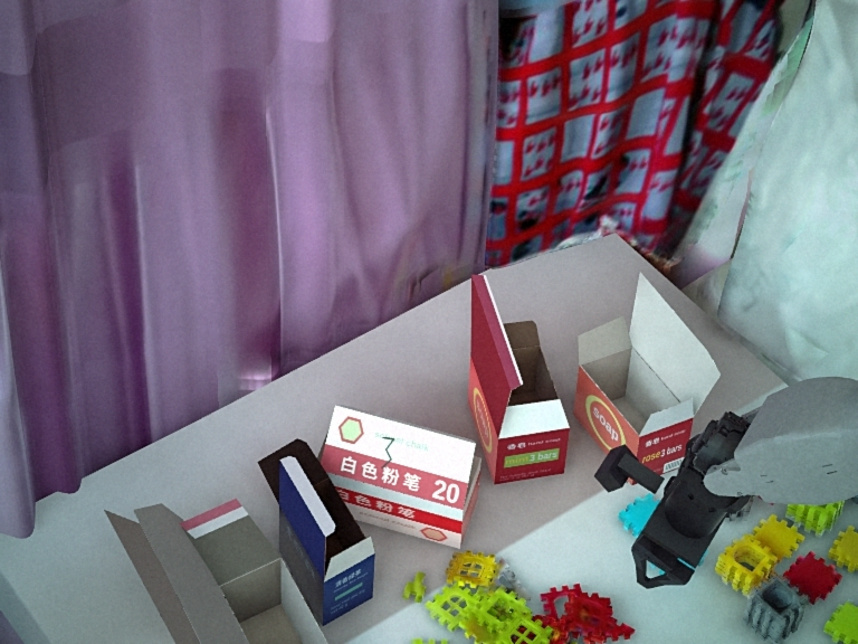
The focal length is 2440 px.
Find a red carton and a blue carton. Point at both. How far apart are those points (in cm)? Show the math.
Red carton: at (502, 407), depth: about 266.8 cm
Blue carton: at (297, 489), depth: about 255.7 cm
Difference across the image: about 23.2 cm
Depth difference = 266.8 - 255.7 = 11.1 cm
Total distance = sqrt(difference across the image^2 + depth difference^2) = sqrt(23.2^2 + 11.1^2) = 25.7 cm
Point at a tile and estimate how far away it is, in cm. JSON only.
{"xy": [479, 636], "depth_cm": 259.1}
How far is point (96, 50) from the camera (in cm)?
234.9
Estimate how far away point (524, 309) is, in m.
2.931
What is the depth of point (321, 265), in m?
2.787
